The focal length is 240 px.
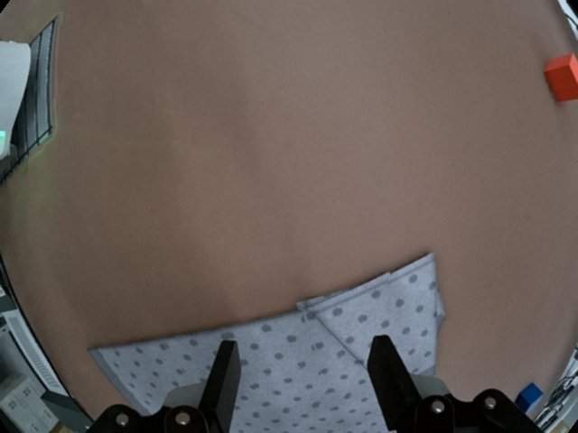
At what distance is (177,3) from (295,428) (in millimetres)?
499

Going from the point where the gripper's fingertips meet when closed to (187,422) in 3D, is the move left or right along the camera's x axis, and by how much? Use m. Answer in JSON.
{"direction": "left", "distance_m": 0.034}

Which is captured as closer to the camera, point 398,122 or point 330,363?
point 398,122

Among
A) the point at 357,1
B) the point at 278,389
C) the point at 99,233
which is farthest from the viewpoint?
the point at 278,389

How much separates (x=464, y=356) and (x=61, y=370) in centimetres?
63.5

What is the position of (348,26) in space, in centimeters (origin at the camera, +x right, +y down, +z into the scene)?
(5.1, -16.5, 16.2)

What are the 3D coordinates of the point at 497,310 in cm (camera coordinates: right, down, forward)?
(26.5, 12.0, 21.3)

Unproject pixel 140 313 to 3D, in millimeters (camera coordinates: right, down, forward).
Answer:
(-152, 99, 204)

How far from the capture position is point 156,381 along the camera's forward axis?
21.2 cm

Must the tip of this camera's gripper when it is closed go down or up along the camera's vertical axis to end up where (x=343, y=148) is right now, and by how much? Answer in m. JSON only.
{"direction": "up", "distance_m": 0.112}

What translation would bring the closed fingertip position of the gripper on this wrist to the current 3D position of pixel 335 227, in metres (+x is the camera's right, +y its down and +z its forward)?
(0.030, -0.050, 0.095)

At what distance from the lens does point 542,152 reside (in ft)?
0.59

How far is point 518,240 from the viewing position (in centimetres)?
19.8

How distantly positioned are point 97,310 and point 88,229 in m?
0.10

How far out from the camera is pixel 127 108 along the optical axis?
0.17 m

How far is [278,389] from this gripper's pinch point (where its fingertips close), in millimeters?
174

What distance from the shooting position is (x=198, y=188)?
0.18m

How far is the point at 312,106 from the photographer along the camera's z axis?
0.575ft

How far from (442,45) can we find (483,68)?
0.188ft

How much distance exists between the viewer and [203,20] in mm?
159

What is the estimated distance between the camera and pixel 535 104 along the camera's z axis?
17.0 centimetres

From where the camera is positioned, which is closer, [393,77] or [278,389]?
[393,77]

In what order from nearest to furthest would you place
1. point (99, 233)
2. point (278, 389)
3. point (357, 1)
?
point (357, 1), point (99, 233), point (278, 389)

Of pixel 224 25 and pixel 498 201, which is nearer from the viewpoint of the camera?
pixel 224 25

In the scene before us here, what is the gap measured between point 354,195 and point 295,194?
47mm

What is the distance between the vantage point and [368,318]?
0.20 meters

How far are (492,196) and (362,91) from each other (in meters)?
0.17
